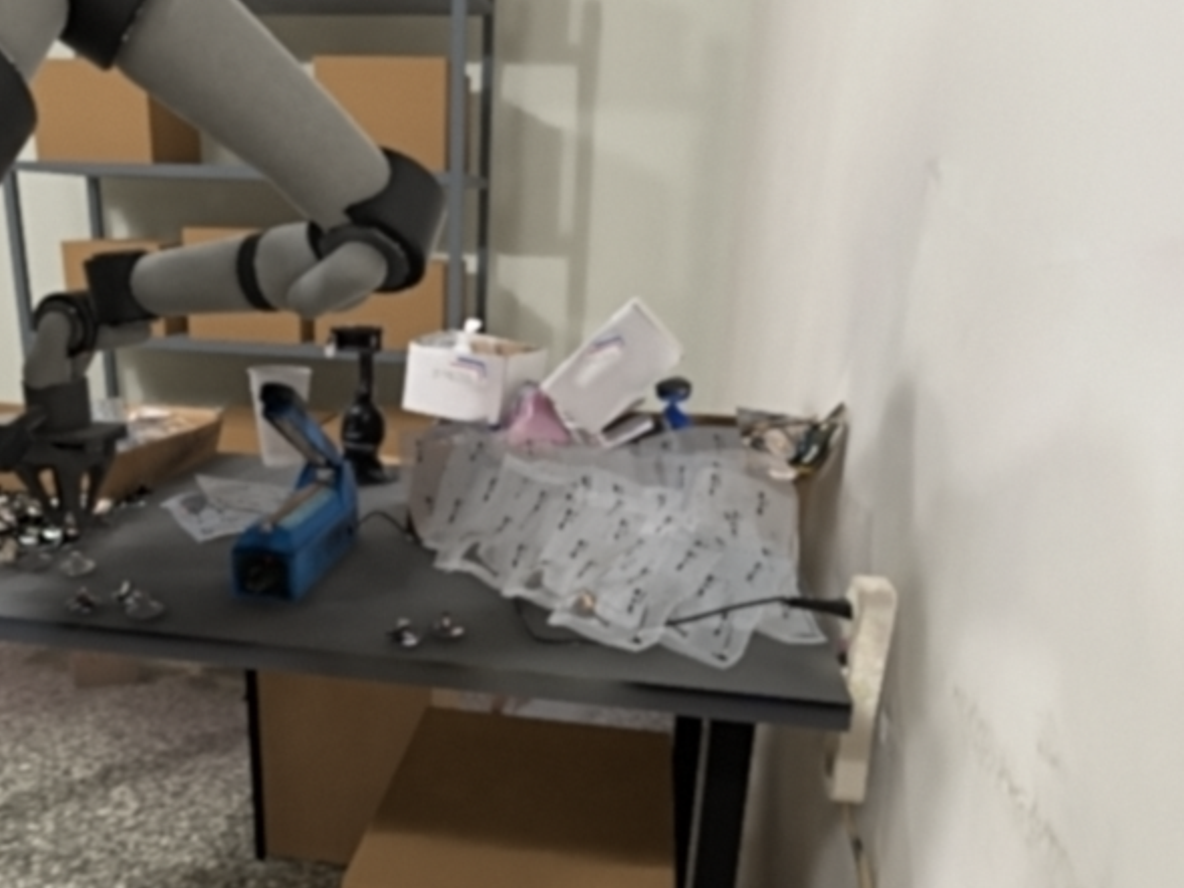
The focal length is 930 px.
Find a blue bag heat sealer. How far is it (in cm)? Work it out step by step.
Pixel: (304, 539)
Endpoints: (285, 600), (315, 423)
Apparent size = √((315 - 285)² + (600 - 423)²) = 180 px
Actual size ≈ 17.9 cm
Distance from the camera = focal length × actual size / apparent size = 930 × 17.9 / 180 = 92.5 cm
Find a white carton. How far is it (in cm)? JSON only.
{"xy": [455, 380], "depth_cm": 111.0}
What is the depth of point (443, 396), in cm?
112.3
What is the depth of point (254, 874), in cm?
161.6
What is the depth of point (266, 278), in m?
0.709
